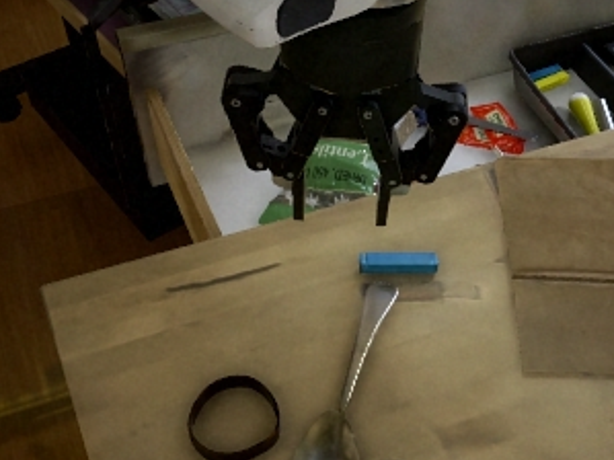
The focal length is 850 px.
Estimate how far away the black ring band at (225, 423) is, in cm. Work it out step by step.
Physical size ≈ 5.7 cm
Opposite edges: (191, 441), (274, 399)
Size in pixels = √((274 - 191)² + (441 - 399)²) = 93 px
Distance = focal length × physical size / size in pixels = 850 × 5.7 / 93 = 52.1 cm
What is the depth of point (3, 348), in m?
1.632
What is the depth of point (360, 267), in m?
0.607
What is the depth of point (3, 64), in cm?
215.4
